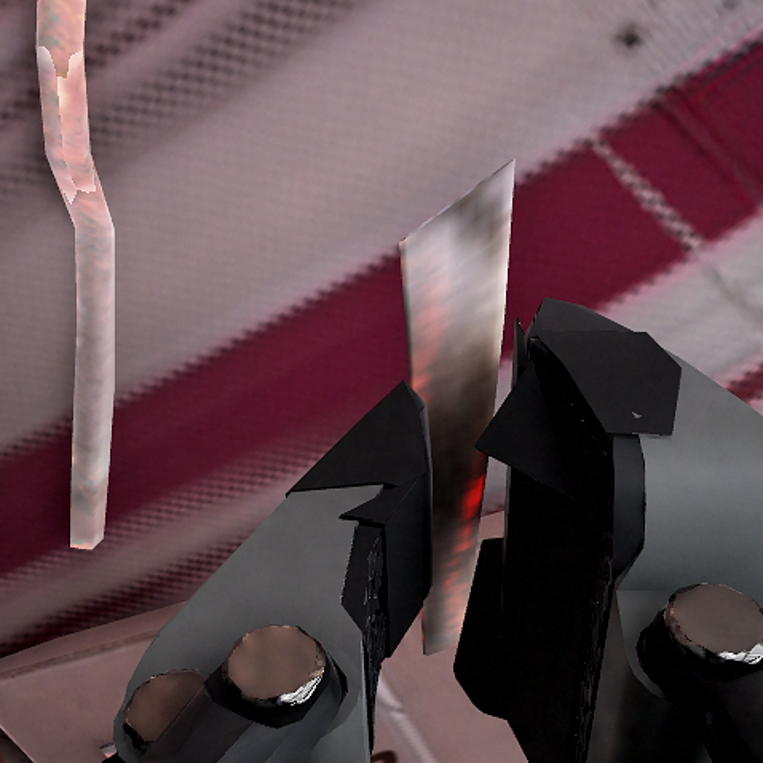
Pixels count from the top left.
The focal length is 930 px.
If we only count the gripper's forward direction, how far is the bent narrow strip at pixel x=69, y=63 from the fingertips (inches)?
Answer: 1.4 in.
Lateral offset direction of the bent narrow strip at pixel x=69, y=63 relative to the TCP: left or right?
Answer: Left.
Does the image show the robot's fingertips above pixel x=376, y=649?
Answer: Yes.
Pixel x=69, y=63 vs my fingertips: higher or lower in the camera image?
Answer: Higher.
